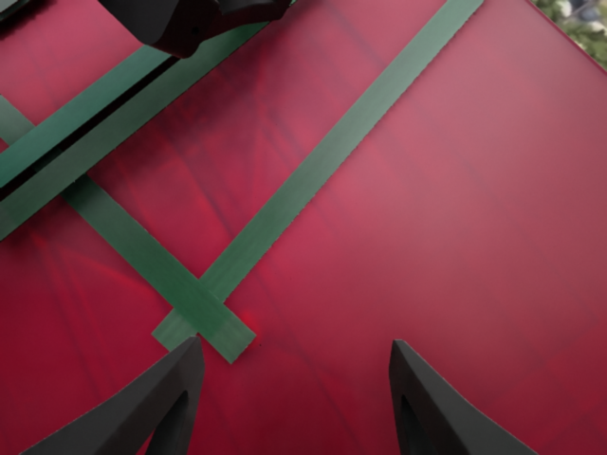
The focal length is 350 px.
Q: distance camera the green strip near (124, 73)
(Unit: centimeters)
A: 18.0 centimeters
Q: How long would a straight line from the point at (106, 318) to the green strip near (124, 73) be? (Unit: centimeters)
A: 12.2 centimeters
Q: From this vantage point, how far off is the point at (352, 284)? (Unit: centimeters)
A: 15.5 centimeters
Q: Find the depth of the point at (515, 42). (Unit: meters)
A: 0.185 meters
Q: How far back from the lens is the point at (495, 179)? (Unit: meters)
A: 0.166 meters
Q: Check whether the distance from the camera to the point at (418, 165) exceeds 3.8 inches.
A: yes
